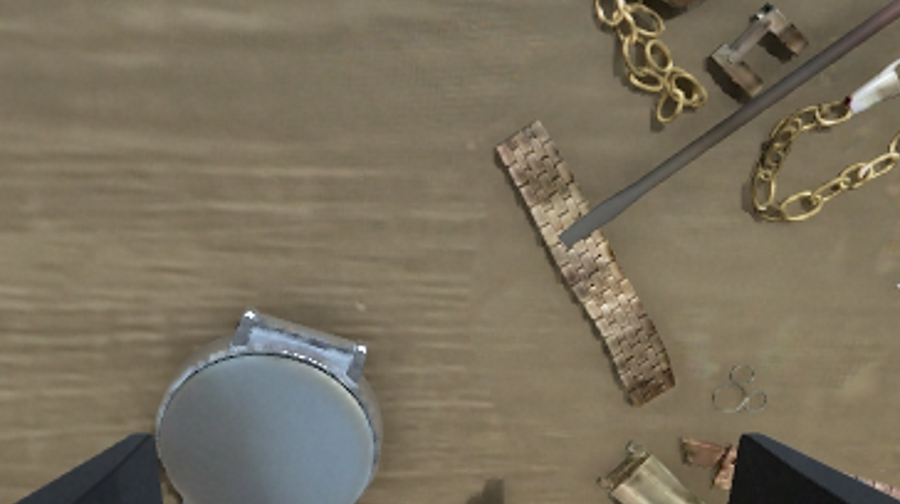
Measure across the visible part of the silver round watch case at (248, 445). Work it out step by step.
Actual size ≈ 4.5 cm
Edges: (158, 445), (373, 445)
Size in pixels = 373 − 158 = 215 px
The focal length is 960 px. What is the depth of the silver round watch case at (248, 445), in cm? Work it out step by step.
Distance from the camera = focal length × actual size ÷ size in pixels = 960 × 4.5 ÷ 215 = 20.1 cm
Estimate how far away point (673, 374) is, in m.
0.203
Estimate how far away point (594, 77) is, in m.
0.178
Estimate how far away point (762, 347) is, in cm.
20.0
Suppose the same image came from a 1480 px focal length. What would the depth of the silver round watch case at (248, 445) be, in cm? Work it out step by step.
Distance from the camera = focal length × actual size ÷ size in pixels = 1480 × 4.5 ÷ 215 = 31.0 cm
